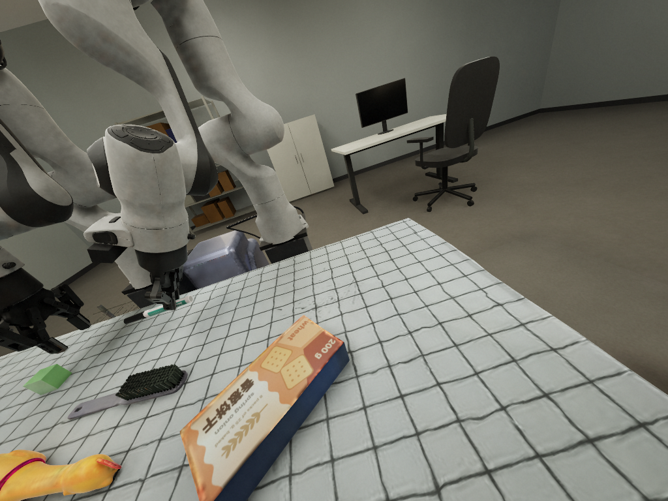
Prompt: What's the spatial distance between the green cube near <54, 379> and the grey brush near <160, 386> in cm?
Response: 31 cm

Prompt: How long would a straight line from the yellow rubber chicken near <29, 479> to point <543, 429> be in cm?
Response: 60 cm

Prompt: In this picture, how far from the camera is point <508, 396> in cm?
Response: 23 cm

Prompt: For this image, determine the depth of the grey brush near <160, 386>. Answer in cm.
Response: 34 cm

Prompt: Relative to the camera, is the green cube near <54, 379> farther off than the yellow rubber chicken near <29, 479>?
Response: yes

